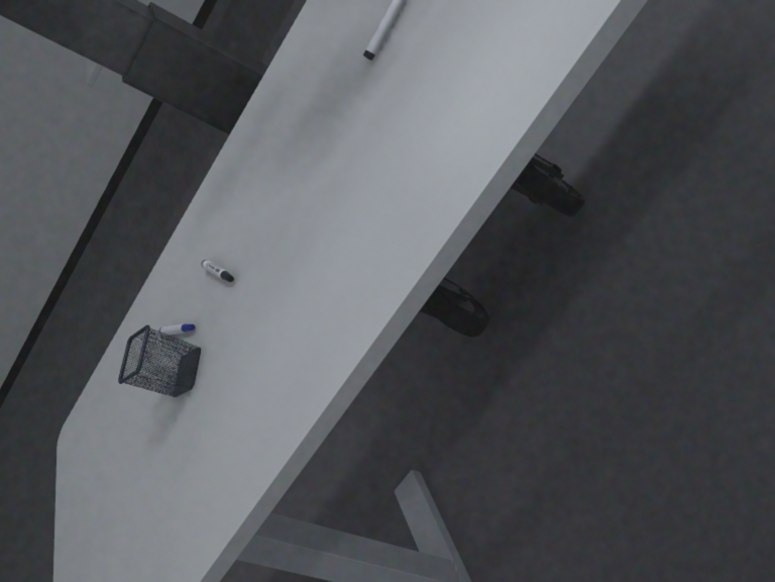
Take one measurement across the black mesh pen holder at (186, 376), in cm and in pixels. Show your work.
Actual size ~ 12.0 cm
Edges: (125, 352), (197, 370)
Size in the image = sqrt((197 - 125)**2 + (370 - 352)**2) = 74 px
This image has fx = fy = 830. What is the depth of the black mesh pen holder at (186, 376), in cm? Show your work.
Depth = focal length * actual size / size in the image = 830 * 12.0 / 74 = 134.6 cm
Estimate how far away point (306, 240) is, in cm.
109.9
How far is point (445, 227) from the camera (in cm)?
83.9
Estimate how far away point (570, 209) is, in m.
1.778
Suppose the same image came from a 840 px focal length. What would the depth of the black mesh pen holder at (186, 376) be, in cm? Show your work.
Depth = focal length * actual size / size in the image = 840 * 12.0 / 74 = 136.2 cm
